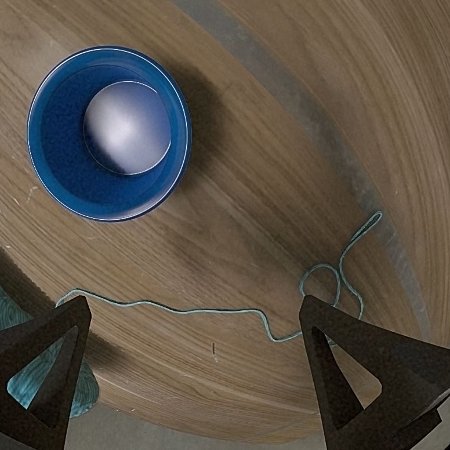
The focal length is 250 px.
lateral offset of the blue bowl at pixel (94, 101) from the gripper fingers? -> Left by 2.4 in
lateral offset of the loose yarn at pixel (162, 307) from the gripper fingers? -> Left by 1.1 in
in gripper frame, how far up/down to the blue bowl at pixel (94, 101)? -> Up by 3.6 in
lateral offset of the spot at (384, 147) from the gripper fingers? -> Right by 5.5 in
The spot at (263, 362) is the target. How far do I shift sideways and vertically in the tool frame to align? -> Right by 3.0 in and down by 6.8 in
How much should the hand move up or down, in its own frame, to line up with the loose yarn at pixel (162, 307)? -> Down by 2.7 in
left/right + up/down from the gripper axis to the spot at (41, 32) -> Left by 4.1 in and up by 5.8 in
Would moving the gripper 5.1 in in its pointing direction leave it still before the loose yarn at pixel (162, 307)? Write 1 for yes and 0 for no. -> 0
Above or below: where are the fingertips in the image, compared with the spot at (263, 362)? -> Above
